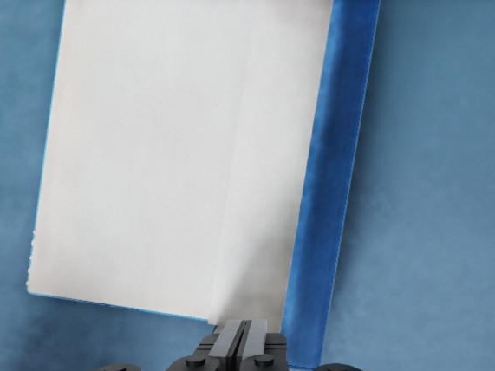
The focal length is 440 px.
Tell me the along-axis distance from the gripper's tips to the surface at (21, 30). Approx. 2.3 inches.
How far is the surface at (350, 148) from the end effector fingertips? Around 3.3 inches to the surface at (350, 148).
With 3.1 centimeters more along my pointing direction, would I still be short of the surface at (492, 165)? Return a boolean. true
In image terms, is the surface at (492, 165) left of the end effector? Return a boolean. false
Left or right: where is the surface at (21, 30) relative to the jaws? For the surface at (21, 30), it's left.
